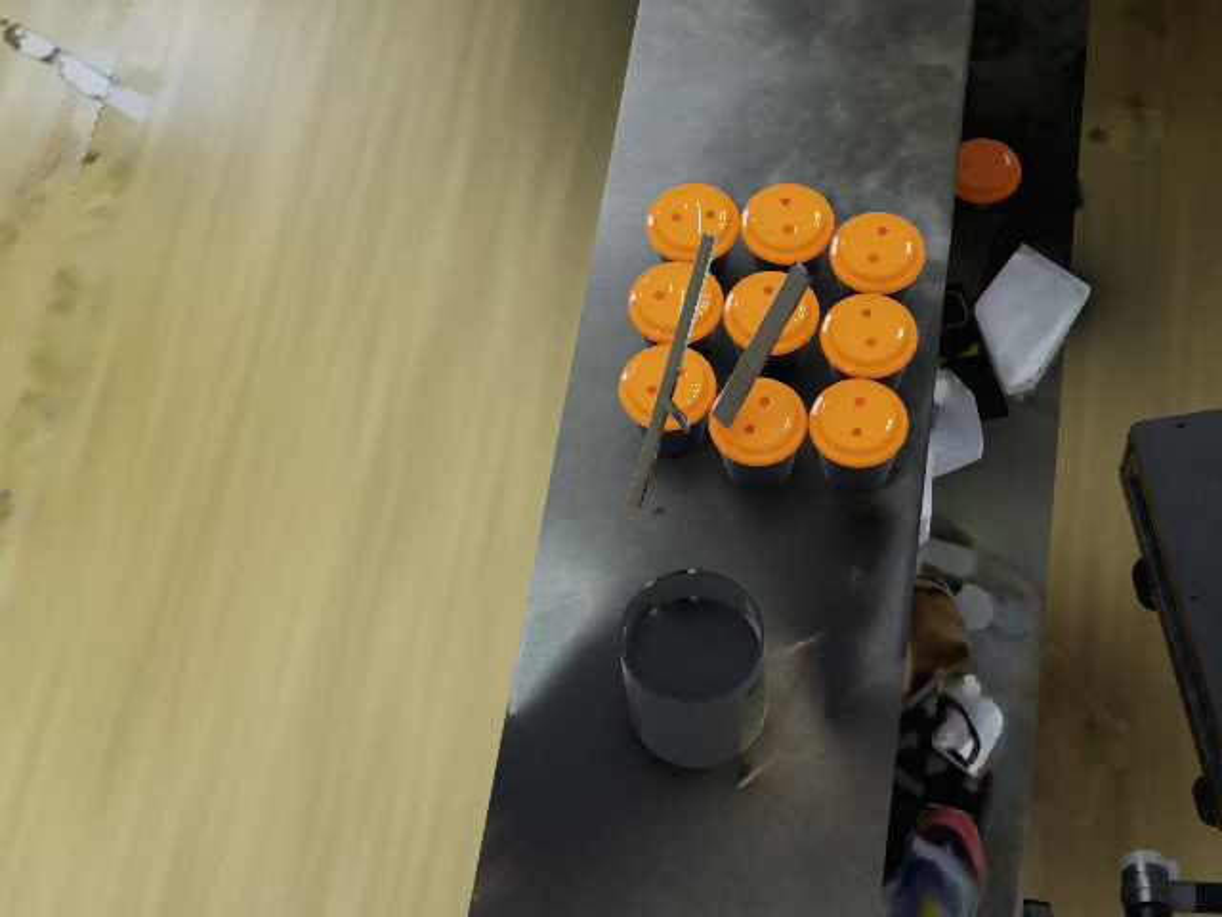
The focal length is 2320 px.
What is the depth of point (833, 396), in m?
2.118
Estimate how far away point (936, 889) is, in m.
2.269
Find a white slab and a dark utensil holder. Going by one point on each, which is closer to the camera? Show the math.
White slab: at (1032, 281), depth ≈ 264.1 cm
Dark utensil holder: at (697, 707), depth ≈ 193.8 cm
Comparison: 193.8 < 264.1
Answer: dark utensil holder
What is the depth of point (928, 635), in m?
2.413
